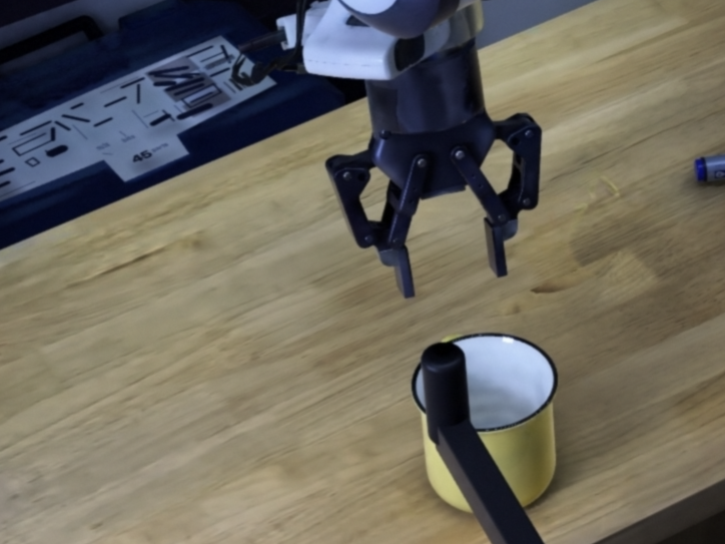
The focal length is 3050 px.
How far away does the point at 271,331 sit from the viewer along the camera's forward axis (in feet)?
7.185

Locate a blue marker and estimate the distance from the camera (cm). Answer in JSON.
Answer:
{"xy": [722, 170], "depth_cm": 226.7}

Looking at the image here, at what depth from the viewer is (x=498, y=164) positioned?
231.7cm

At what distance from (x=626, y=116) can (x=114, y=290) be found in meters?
0.421

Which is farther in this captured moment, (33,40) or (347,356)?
(33,40)

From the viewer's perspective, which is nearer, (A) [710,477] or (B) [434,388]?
(B) [434,388]

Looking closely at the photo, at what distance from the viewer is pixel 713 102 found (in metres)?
2.353

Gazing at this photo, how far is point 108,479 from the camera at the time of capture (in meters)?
2.085

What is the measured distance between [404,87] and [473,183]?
9.1cm

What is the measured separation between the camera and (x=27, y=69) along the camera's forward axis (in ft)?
9.366

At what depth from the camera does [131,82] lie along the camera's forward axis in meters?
2.808

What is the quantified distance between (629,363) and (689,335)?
5.1cm

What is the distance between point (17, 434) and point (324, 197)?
32.3 cm

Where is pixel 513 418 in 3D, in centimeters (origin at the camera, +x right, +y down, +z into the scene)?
(10.2, 9.9, 207.0)

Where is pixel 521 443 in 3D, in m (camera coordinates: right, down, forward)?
(0.103, 0.111, 1.984)

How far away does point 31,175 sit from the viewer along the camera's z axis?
2710mm

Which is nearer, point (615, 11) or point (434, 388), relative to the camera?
point (434, 388)

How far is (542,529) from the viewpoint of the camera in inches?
79.25
